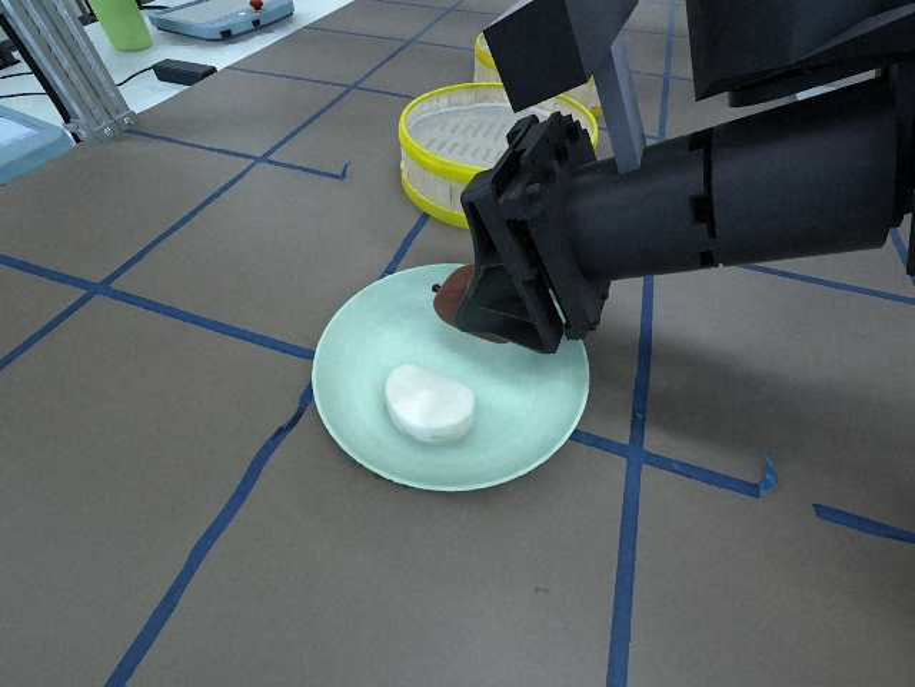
- Can I get the width of the white bun at (423,398)? Use a full sentence.
- A grasp on the white bun at (423,398) requires a jaw opening of about 6 cm.
- Measure how far the reddish-brown bun at (456,286) and the green drink bottle at (120,15) are from each other. Use a full sentence.
- The distance of the reddish-brown bun at (456,286) from the green drink bottle at (120,15) is about 120 cm.
- Is it the reddish-brown bun at (456,286) or the green drink bottle at (120,15) that's farther from the camera? Use a full sentence.
- Of the reddish-brown bun at (456,286) and the green drink bottle at (120,15), the one sitting further away is the green drink bottle.
